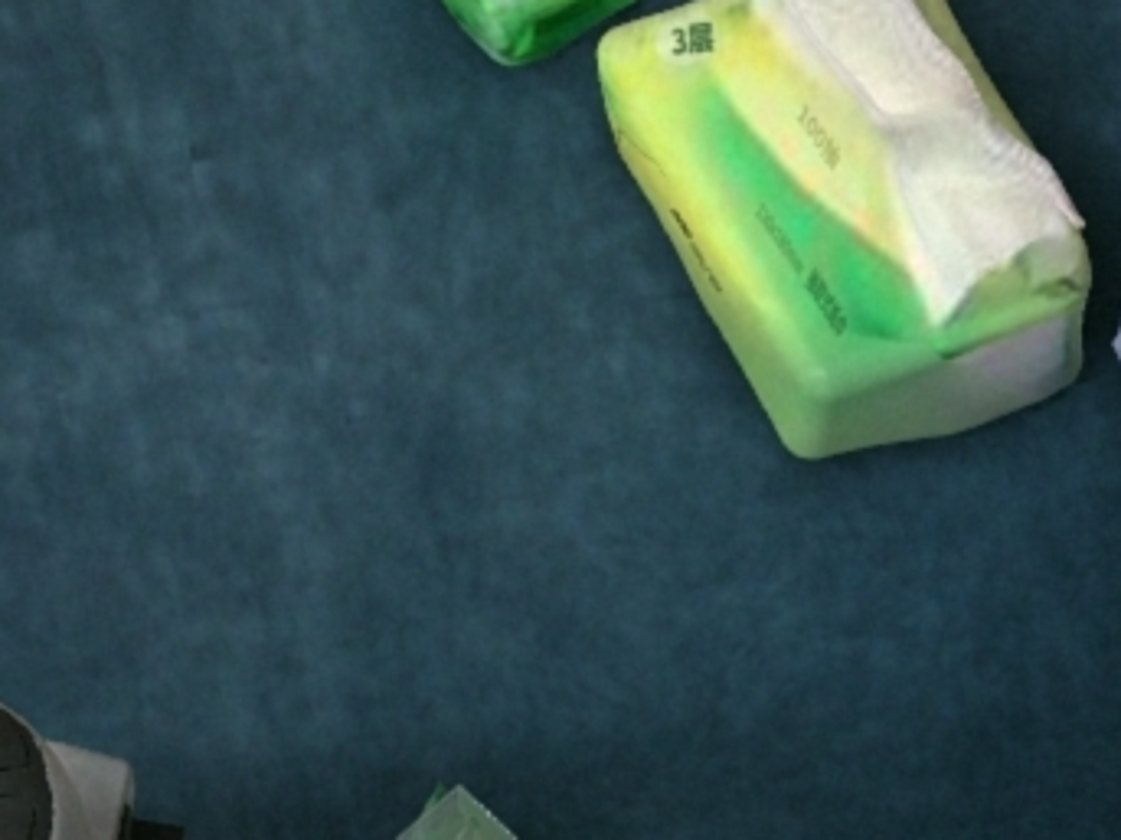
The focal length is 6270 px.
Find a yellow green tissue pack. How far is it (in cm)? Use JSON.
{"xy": [955, 263], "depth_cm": 180.1}
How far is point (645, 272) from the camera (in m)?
1.87
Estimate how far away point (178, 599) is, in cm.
182.4
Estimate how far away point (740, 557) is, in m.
1.83
